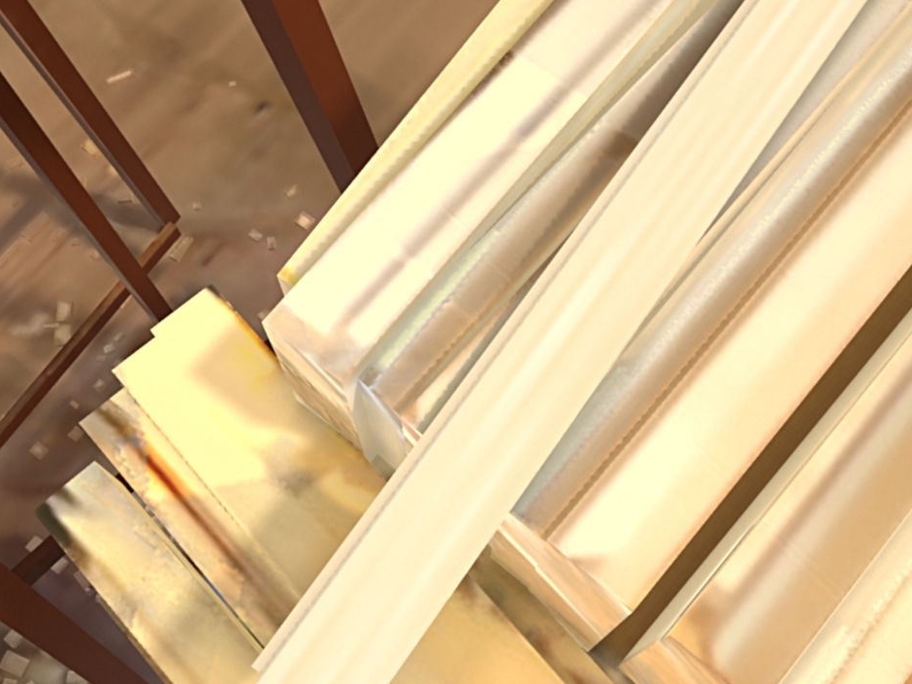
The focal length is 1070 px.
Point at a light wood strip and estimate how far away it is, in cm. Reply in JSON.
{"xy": [338, 671], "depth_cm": 21.0}
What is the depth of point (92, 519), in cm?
30.1
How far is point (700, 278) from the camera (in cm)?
25.9
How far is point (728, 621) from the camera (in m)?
0.234
